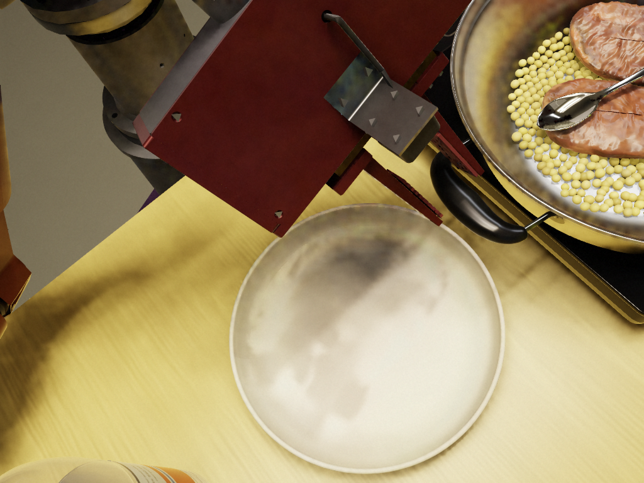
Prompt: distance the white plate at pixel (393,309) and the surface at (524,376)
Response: 11.1 cm.

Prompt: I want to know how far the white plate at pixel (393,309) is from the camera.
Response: 44.5 cm.

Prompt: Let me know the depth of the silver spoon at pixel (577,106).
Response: 41.1 cm.

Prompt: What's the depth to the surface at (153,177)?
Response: 61.6 cm.

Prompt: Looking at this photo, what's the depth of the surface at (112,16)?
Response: 42.4 cm.

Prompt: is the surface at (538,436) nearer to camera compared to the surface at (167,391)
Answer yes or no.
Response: Yes.

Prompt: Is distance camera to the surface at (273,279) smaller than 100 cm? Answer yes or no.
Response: Yes.

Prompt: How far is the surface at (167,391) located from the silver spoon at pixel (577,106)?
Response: 39.7 cm.

